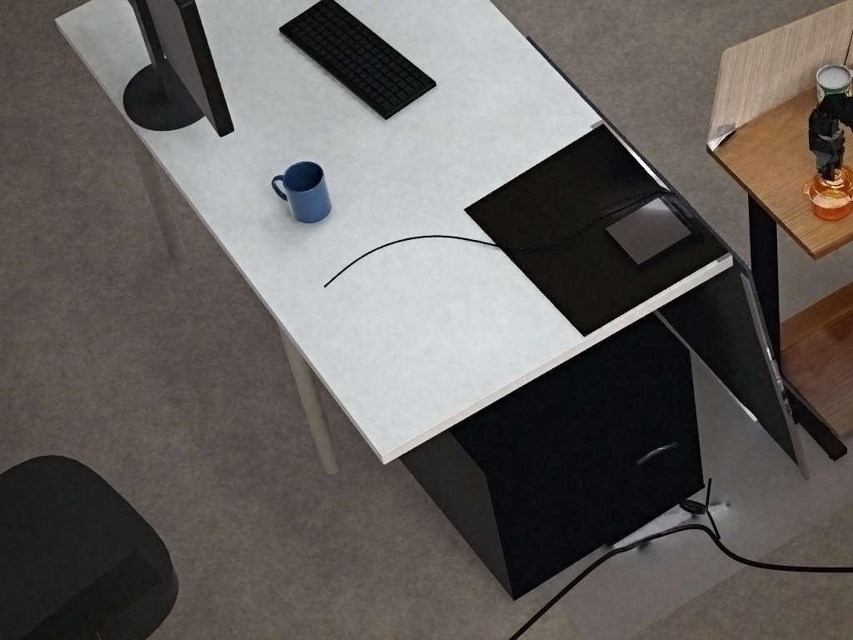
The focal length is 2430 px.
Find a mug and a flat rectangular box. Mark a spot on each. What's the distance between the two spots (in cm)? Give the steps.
Mug: at (307, 185), depth ≈ 466.1 cm
Flat rectangular box: at (643, 234), depth ≈ 447.4 cm
Offset in the image plane ≈ 63.6 cm
Depth offset = 466.1 − 447.4 = 18.7 cm
Distance = √(offset in the image plane² + depth offset²) = √(63.6² + 18.7²) = 66.3 cm
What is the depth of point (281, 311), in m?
4.514
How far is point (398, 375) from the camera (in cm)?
437.8
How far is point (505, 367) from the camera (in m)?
4.353
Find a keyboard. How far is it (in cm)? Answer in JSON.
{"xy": [321, 34], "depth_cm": 493.3}
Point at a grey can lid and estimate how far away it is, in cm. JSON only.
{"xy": [830, 72], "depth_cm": 463.3}
